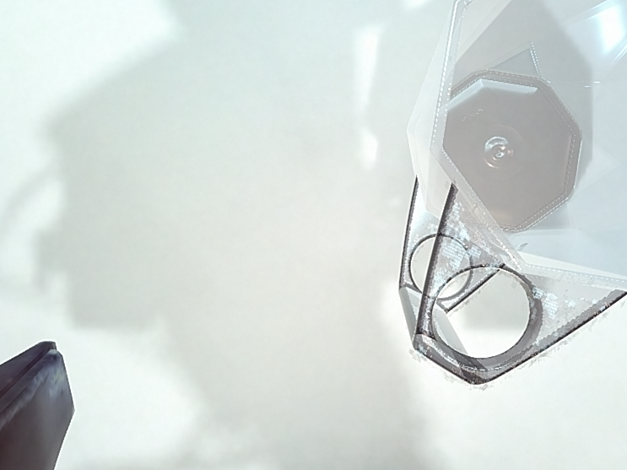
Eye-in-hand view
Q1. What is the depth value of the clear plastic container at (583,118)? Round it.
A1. About 0.22 m.

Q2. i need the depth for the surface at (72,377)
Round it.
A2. About 0.24 m.

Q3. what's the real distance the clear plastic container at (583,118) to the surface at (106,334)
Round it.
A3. About 0.19 m.

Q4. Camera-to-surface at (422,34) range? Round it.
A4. About 0.23 m.

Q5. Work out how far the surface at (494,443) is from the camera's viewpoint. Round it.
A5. About 0.23 m.

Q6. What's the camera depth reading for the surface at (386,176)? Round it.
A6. About 0.23 m.

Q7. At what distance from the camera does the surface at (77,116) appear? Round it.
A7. About 0.23 m.

